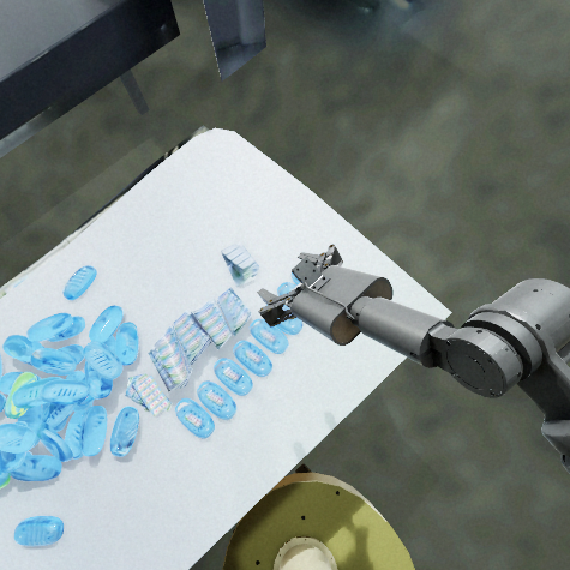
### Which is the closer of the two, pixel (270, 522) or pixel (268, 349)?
Pixel (268, 349) is closer to the camera.

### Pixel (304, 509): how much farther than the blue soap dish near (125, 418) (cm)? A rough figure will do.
Just about 23 cm.

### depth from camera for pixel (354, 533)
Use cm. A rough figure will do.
98 cm, roughly.

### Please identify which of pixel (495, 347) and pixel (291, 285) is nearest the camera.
Pixel (495, 347), it seems.

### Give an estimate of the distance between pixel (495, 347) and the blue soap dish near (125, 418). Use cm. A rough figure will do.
About 81 cm apart.

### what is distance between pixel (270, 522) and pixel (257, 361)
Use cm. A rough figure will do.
Around 58 cm, point to point.

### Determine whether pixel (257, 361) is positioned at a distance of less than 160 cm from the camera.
Yep.

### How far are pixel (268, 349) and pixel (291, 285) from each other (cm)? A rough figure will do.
roughly 18 cm

